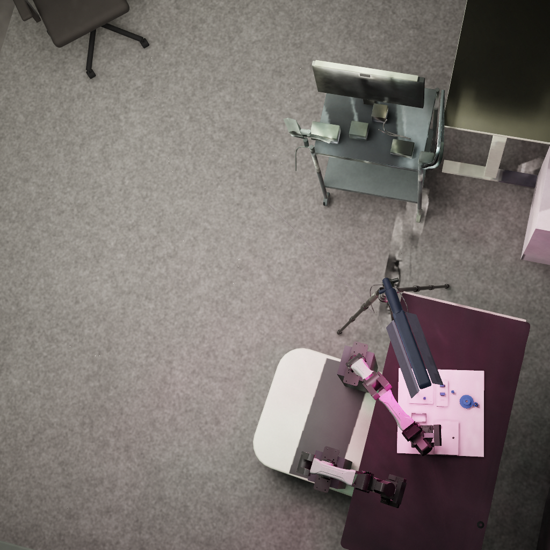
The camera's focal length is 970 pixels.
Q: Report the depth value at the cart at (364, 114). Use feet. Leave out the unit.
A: 15.5
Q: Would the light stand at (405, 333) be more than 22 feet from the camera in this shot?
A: No.
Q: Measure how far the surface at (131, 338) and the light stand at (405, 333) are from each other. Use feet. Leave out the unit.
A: 7.0
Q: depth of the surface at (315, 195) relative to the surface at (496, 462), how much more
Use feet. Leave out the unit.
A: 4.2
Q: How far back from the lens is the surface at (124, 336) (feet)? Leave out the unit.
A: 18.2
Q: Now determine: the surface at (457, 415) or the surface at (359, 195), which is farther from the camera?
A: surface at (359, 195)
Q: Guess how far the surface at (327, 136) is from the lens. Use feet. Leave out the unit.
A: 15.3
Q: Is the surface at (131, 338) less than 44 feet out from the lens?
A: Yes.
